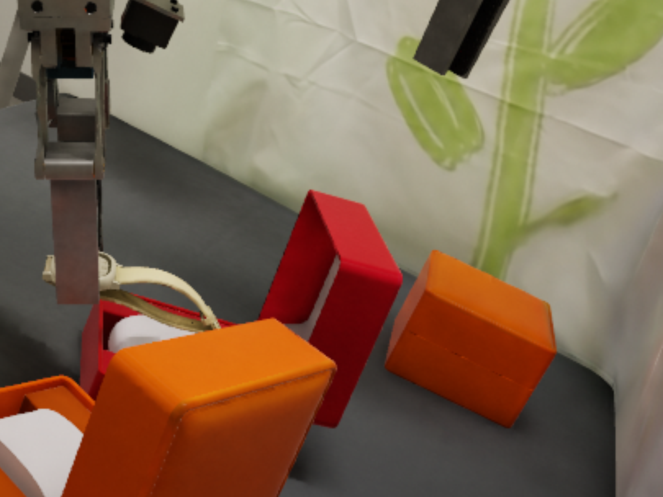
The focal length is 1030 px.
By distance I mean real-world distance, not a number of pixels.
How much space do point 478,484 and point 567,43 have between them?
393 millimetres

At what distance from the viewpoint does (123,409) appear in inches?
14.00

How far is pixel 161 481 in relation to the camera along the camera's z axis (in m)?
0.35

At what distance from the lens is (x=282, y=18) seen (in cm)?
92.4

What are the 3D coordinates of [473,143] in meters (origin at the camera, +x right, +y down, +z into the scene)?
(0.124, -0.092, 0.909)

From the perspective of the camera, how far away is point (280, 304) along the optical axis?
25.46 inches

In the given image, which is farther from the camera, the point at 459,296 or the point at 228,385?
the point at 459,296

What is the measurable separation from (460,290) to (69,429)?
369 mm

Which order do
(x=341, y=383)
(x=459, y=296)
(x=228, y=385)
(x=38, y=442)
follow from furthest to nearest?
(x=459, y=296)
(x=341, y=383)
(x=38, y=442)
(x=228, y=385)

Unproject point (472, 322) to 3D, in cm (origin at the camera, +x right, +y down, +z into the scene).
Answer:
(10.1, 5.4, 74.5)

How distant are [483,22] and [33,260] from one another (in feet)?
1.09

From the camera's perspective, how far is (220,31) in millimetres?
952

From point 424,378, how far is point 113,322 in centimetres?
26.2

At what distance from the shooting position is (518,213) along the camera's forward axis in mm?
921

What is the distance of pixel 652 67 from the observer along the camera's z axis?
34.35 inches

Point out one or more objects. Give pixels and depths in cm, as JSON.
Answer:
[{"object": "orange box", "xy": [187, 452], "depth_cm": 35.5}, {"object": "cream wristwatch", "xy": [107, 280], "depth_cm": 53.2}]

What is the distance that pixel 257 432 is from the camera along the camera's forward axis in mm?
388

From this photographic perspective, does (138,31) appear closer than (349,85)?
Yes
